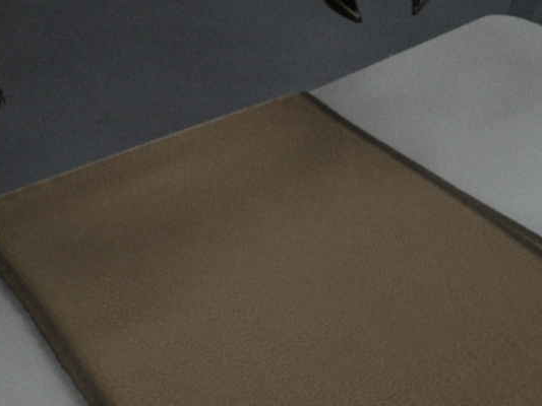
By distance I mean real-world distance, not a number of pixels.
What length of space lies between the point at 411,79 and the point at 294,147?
0.634ft

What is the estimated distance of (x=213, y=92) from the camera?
236.2 cm

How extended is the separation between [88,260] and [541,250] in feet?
1.05

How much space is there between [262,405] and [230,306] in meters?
0.08

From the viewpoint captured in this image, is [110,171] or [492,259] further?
[110,171]

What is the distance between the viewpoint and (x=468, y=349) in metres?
0.47

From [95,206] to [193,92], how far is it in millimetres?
1825

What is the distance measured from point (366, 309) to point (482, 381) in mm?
84

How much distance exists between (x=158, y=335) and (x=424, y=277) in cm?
18.5

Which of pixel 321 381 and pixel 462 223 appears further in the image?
pixel 462 223

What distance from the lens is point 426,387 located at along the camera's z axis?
0.45 m

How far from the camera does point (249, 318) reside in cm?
48.0

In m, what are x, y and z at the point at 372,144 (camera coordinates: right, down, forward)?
(0.087, -0.050, 0.660)

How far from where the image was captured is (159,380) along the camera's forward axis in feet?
1.43

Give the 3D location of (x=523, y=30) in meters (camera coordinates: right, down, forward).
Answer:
(0.294, -0.201, 0.897)

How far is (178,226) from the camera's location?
1.802ft

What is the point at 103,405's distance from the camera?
1.370 ft

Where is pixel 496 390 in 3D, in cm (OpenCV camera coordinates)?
(13.1, 10.9, 44.6)

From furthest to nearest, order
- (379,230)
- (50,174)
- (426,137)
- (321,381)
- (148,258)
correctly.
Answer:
(50,174), (426,137), (379,230), (148,258), (321,381)

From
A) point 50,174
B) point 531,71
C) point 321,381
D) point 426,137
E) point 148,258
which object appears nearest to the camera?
point 321,381

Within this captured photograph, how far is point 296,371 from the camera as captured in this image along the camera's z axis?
17.61 inches

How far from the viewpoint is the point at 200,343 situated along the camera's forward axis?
46.0 centimetres

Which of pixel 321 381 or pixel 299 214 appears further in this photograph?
pixel 299 214
